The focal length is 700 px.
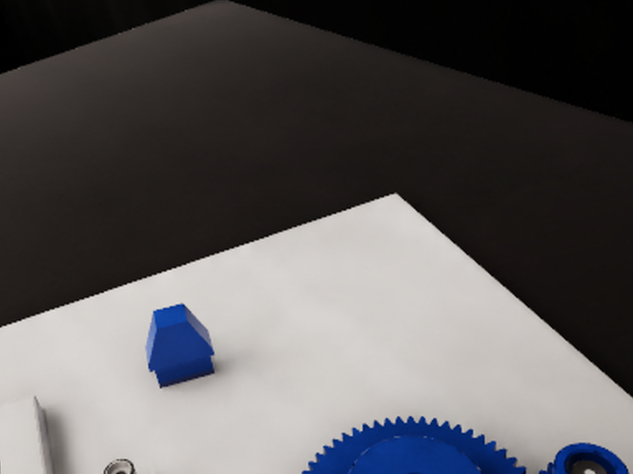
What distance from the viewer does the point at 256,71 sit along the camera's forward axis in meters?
0.457

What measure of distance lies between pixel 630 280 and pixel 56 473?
0.202 meters

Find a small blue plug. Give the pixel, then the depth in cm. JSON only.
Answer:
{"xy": [168, 356], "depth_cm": 21.8}

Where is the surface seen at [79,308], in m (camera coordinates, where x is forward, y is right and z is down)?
(0.264, -0.091, 0.028)

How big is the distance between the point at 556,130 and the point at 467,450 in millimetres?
210

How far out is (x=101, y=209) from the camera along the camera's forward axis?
1.096ft

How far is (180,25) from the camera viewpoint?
21.86 inches

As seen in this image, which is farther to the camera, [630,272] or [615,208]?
[615,208]

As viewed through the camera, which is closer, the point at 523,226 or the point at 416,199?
the point at 523,226

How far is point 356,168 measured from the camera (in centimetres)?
34.2

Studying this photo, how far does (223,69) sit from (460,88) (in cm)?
15.9

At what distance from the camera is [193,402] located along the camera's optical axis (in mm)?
221

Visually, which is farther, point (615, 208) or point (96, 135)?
point (96, 135)

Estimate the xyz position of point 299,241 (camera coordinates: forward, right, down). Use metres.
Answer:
(0.287, -0.007, 0.002)

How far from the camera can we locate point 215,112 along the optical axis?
1.350 feet

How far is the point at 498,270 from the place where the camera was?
270 mm

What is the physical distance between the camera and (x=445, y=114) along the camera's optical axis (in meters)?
0.378

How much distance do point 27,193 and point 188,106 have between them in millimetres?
116
